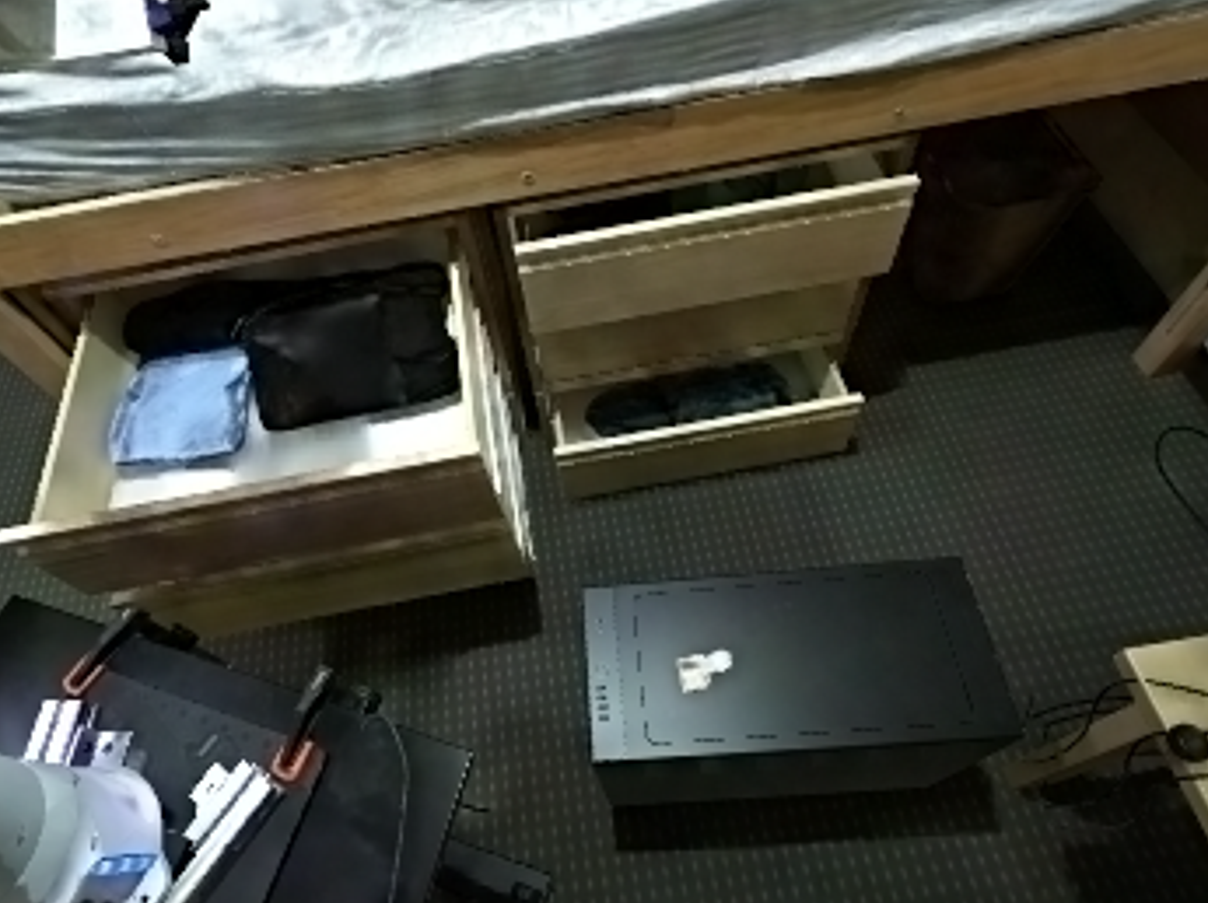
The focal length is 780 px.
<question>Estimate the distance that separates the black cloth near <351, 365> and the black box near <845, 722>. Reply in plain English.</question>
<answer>Around 0.840 metres.</answer>
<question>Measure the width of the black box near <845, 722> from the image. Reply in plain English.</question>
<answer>Best guess: 0.538 metres.</answer>
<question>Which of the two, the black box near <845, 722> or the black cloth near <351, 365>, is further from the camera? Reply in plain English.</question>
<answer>the black cloth</answer>
